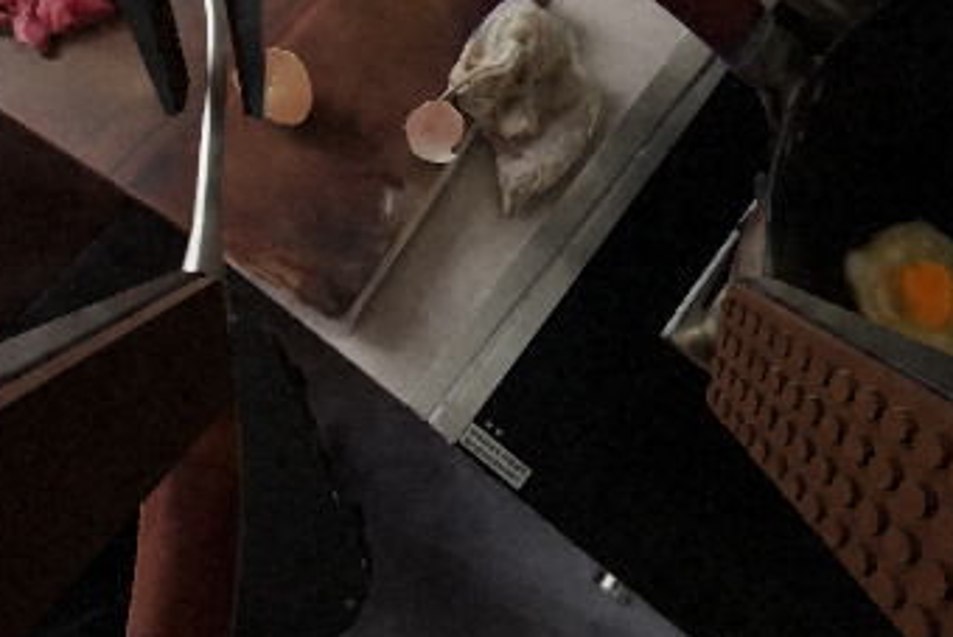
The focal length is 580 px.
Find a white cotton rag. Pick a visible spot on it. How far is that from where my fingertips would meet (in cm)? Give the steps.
Where the fingertips would meet: at (468, 316), depth ≈ 10.3 cm
White cotton rag: at (519, 65), depth ≈ 41.1 cm
Forward = object depth - fingertip depth = 41.1 - 10.3 = 30.8 cm
Right of the fingertips ≈ 4.6 cm
Down from the fingertips ≈ -18.8 cm
Distance = sqrt(forward^2 + right^2 + down^2) = sqrt(30.8^2 + 4.6^2 + (-18.8)^2) = 36.4 cm
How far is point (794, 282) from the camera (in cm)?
33.3
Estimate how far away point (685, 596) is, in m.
0.411
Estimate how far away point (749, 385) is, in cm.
7.9
